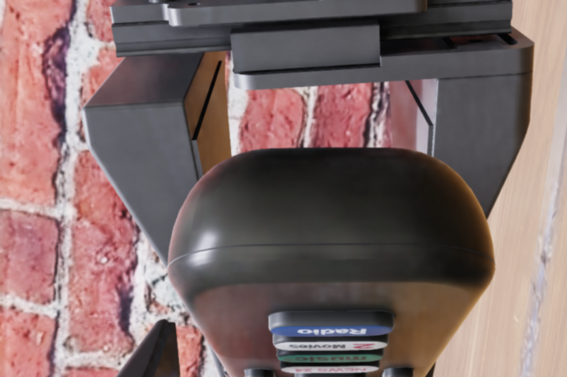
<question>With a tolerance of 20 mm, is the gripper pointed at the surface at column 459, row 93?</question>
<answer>No.</answer>
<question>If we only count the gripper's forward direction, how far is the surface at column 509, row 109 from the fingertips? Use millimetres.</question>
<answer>45</answer>
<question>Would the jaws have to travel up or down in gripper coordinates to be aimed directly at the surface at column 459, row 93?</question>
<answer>up</answer>
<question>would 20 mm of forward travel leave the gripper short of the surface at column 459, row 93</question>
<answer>Yes.</answer>
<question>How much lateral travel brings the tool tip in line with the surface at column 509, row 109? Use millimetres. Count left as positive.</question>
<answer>-25</answer>
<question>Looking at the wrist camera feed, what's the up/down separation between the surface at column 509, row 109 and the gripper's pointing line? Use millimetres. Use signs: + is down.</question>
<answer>-28</answer>
